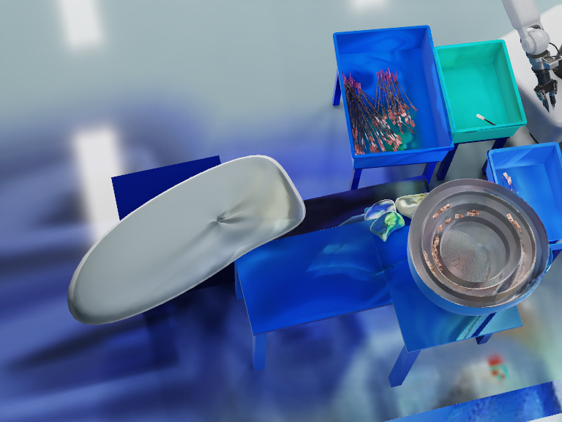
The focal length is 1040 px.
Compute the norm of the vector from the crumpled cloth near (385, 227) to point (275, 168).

~0.49 metres

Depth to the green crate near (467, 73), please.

~4.51 metres

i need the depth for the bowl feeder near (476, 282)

~3.64 metres

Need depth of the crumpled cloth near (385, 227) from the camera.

~4.01 metres

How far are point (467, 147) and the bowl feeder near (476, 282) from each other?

~1.31 metres

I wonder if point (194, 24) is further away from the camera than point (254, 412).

yep

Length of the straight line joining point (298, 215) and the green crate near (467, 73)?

~1.08 metres

